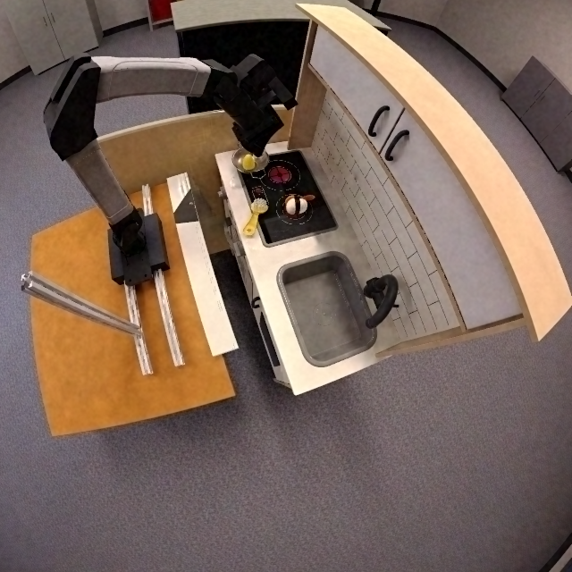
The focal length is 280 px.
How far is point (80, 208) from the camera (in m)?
1.28
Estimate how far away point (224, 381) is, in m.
0.58
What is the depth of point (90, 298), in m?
0.59
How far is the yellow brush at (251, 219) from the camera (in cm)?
66.5
